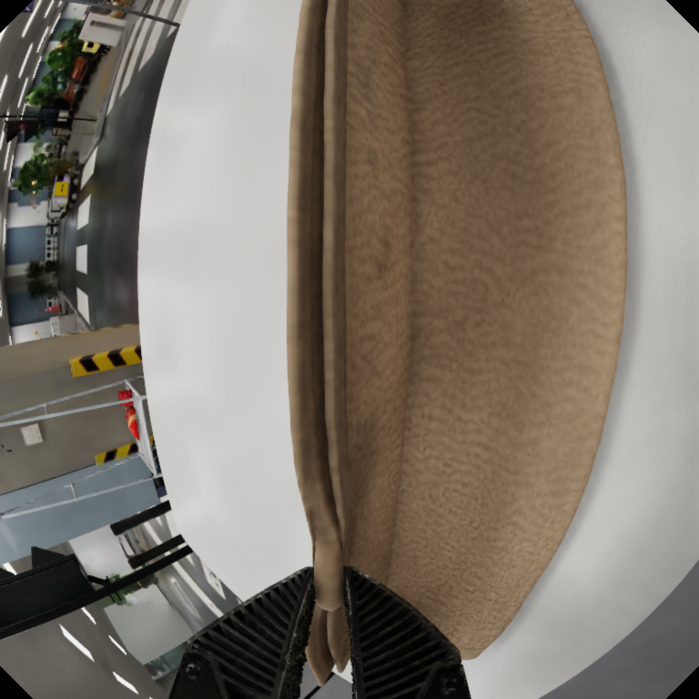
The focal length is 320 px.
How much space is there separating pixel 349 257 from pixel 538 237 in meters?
0.073

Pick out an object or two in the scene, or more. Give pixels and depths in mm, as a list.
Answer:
- rack (139, 415): 1544 mm
- post (121, 527): 1318 mm

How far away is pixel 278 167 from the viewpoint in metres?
0.189

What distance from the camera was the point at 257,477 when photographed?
0.267m

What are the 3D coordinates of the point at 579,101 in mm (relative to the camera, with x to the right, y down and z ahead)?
(90, -97, 78)

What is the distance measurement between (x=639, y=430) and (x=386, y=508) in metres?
0.129

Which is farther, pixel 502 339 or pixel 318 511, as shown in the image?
pixel 502 339

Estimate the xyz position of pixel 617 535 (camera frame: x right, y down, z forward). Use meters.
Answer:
(0.133, 0.092, 0.103)

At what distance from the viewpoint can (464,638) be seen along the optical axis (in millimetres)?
142

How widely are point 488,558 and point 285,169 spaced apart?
10.18 inches

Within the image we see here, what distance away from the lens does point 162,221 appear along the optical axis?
305 mm

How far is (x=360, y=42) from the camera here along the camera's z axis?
0.091 m

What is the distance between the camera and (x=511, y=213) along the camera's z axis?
109mm

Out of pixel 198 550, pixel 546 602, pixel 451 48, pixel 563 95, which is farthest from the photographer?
pixel 198 550

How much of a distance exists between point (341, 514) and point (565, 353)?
0.330 ft

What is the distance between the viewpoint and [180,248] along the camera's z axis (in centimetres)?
28.3

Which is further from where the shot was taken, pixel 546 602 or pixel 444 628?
pixel 444 628

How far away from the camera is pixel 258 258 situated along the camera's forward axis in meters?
0.213
